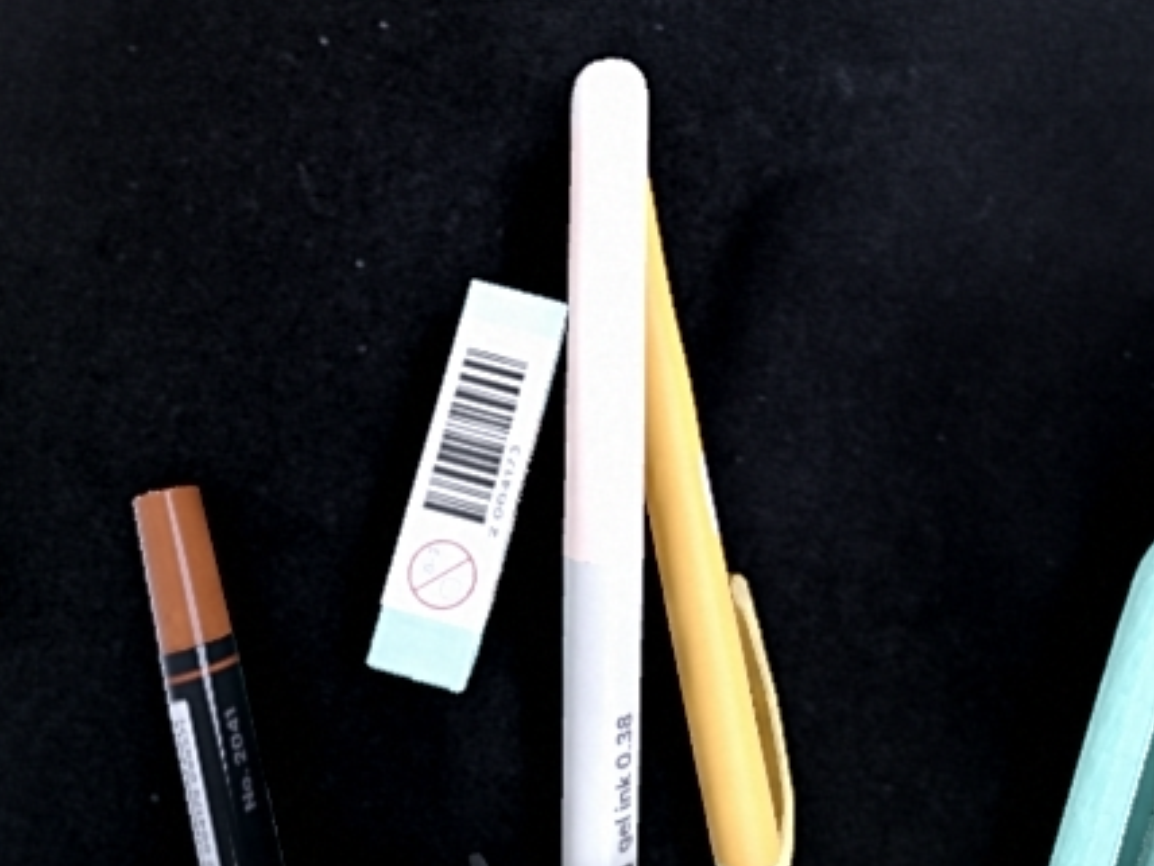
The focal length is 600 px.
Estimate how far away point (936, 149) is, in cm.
10.6
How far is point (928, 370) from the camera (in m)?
0.10
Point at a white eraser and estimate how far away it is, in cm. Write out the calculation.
Location: (470, 538)
Opposite edges: (415, 679), (522, 294)
Span in the image = √((522 - 415)² + (679 - 294)²) = 400 px
Actual span ≈ 5.9 cm
Depth = focal length · actual span / span in the image = 600 · 5.9 / 400 = 8.8 cm
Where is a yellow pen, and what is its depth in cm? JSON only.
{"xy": [764, 797], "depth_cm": 8.9}
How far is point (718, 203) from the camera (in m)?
0.11
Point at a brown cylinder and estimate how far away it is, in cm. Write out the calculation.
Location: (187, 575)
Opposite edges: (165, 488), (196, 644)
Span in the image = √((196 - 165)² + (644 - 488)²) = 159 px
Actual span ≈ 2.5 cm
Depth = focal length · actual span / span in the image = 600 · 2.5 / 159 = 9.4 cm
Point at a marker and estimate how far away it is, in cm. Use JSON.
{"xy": [200, 683], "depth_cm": 9.1}
